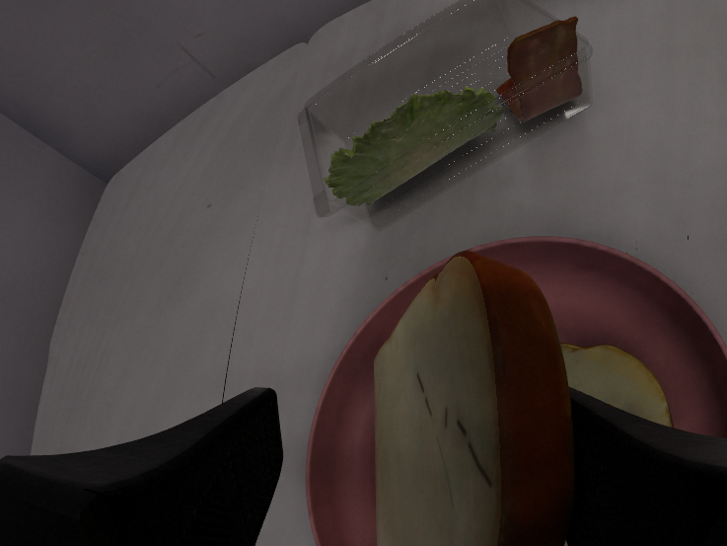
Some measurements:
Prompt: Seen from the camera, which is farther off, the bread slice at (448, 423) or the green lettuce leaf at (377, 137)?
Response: the green lettuce leaf

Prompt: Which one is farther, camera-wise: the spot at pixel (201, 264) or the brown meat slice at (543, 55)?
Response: the spot at pixel (201, 264)

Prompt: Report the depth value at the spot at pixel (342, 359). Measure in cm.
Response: 22.8 centimetres

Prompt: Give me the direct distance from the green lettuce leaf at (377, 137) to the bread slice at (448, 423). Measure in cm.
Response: 15.9 centimetres

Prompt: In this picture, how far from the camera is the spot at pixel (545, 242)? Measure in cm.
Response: 19.1 centimetres

